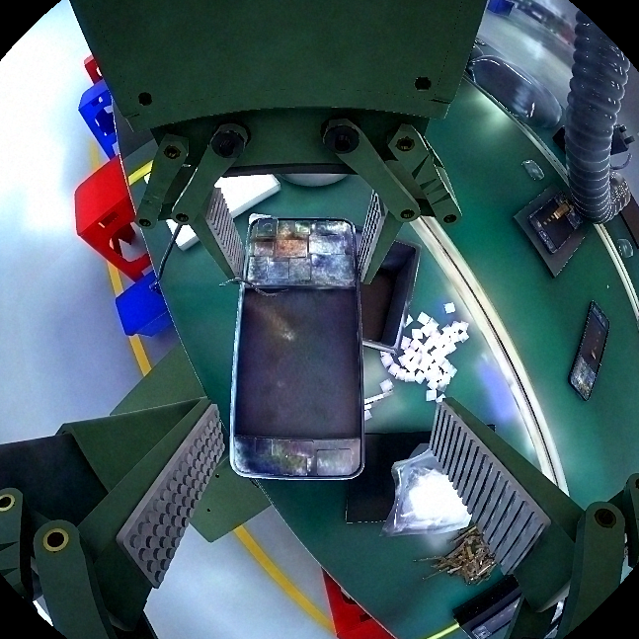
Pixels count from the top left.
Out of the opened black smartphone located at (559, 228) and the disassembled phone located at (277, 326), the one further from the camera is the opened black smartphone.
The distance between the lens and the spot at (473, 148) is 38.7 cm.
From where the picture was taken, the gray hose located at (590, 159) is about 22.1 cm away.
The camera is separated from the spot at (143, 347) by 107.4 cm.
Weighing the spot at (327, 109) against the spot at (411, 30) for camera distance, the nearer is the spot at (411, 30).
In the comparison between the spot at (78, 287) and the spot at (317, 189), the closer to the camera is the spot at (317, 189).
